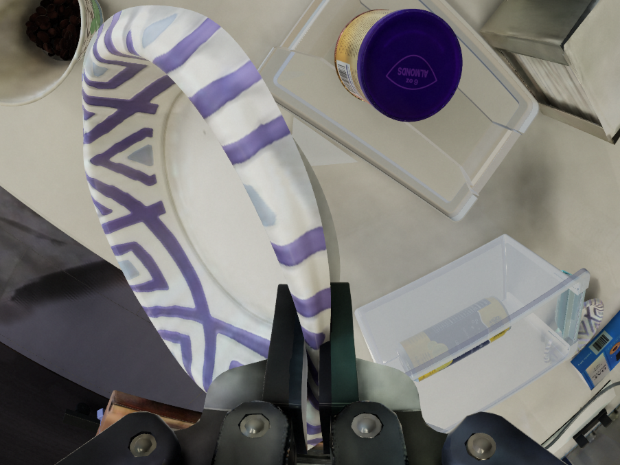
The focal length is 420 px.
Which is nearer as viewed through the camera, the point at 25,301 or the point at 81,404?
the point at 25,301

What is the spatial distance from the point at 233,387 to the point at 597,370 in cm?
96.6

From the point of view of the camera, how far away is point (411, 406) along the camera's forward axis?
7.4cm

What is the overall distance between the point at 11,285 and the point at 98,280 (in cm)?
35.2

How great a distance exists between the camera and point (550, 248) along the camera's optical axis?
1.770ft

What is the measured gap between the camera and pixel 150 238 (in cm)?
18.8

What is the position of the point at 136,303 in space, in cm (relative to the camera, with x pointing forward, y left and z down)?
(140.3, 62.1, 25.7)

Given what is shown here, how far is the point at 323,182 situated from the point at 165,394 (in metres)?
1.603

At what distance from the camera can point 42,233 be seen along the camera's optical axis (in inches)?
46.65

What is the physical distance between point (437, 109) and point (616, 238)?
0.524 m

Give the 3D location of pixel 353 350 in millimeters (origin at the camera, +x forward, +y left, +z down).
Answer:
(83, -9, 24)

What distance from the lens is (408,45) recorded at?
277 millimetres

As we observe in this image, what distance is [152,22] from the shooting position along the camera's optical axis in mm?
88

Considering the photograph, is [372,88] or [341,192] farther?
[341,192]

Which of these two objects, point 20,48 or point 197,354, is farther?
point 20,48

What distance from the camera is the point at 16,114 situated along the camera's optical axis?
11.27 inches

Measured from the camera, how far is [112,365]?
151.1cm

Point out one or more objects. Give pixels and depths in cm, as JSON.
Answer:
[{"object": "blue biscuit box", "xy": [619, 338], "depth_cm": 70.4}]
